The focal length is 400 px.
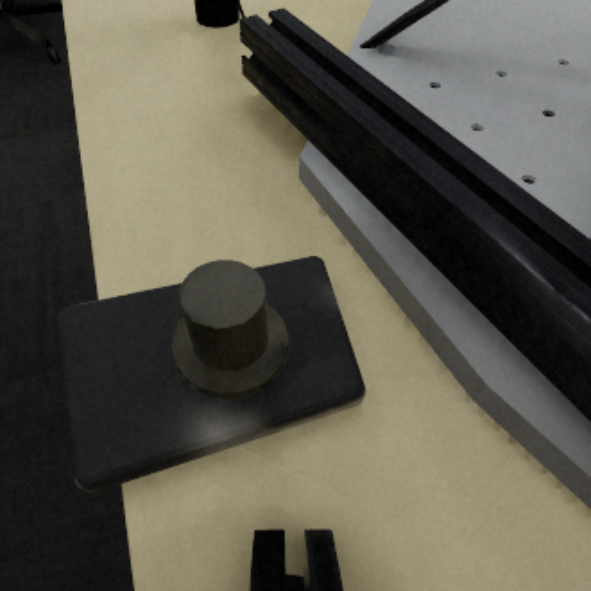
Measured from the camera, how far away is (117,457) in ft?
0.349

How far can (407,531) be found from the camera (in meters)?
0.106

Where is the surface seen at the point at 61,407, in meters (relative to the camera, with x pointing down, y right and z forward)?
(0.269, -0.527, 0.829)

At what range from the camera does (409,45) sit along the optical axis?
0.266 metres

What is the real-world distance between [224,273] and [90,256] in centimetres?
114.5

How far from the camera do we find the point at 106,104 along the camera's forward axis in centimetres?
23.5

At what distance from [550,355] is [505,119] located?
0.465ft

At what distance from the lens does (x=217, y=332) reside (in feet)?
0.337

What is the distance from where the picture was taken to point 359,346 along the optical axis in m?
0.144

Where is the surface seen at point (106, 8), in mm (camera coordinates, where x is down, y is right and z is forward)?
(-196, -140, 313)

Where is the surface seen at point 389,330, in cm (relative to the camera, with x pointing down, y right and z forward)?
(1.7, 3.3, 15.0)

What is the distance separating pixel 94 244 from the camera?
16.9 cm

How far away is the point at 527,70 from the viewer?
0.824 ft

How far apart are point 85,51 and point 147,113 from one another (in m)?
0.087

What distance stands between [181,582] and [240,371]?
0.194ft

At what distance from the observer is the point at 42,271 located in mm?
1067
